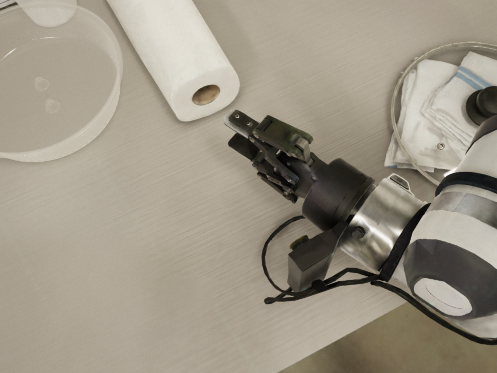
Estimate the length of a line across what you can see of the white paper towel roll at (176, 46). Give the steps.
Physical size: about 10.5 cm
Endpoints: (145, 66), (208, 27)
Size in pixels = sqrt((208 - 145)^2 + (66 - 27)^2) = 74 px
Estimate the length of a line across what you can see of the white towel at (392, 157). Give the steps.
Physical size: about 2.9 cm
Endpoints: (384, 162), (403, 151)
Size in pixels = sqrt((403 - 384)^2 + (162 - 151)^2) = 22 px
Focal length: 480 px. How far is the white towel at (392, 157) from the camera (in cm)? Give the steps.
Depth = focal length * physical size / size in pixels = 480 * 2.9 / 22 = 63.3 cm
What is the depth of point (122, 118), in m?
0.699
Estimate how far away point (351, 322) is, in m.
0.580
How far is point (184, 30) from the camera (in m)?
0.632
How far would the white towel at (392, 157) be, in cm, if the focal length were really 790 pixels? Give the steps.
Depth = focal length * physical size / size in pixels = 790 * 2.9 / 22 = 104.1 cm
